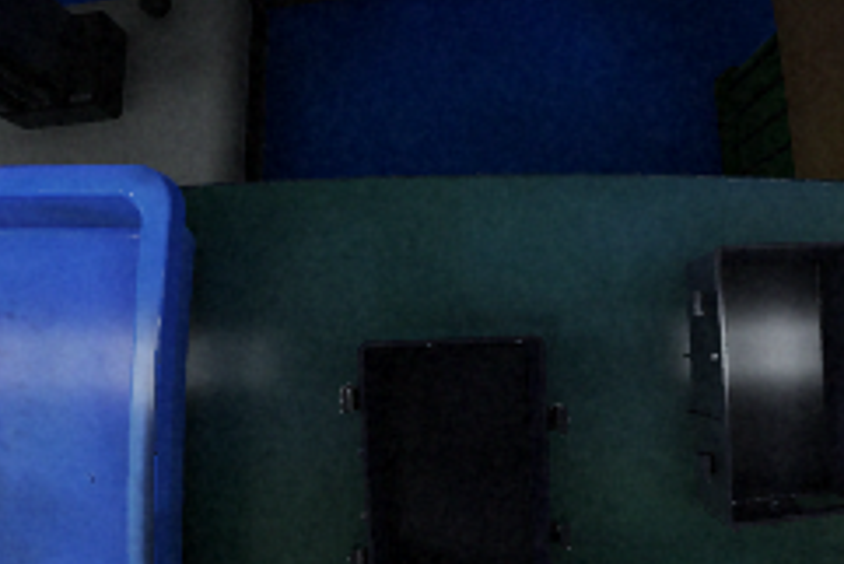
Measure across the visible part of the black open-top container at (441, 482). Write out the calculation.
True size ≈ 8.0 cm
Endpoints: (364, 486), (549, 478)
Size in pixels = √((549 − 364)² + (486 − 478)²) = 185 px
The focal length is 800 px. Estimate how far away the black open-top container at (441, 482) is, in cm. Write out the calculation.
Depth = focal length × true size / size in pixels = 800 × 8.0 / 185 = 34.6 cm
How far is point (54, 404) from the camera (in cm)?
38.0
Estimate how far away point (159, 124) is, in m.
0.962
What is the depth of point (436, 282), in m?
0.387
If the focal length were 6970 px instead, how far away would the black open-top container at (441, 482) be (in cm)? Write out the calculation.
Depth = focal length × true size / size in pixels = 6970 × 8.0 / 185 = 301.4 cm
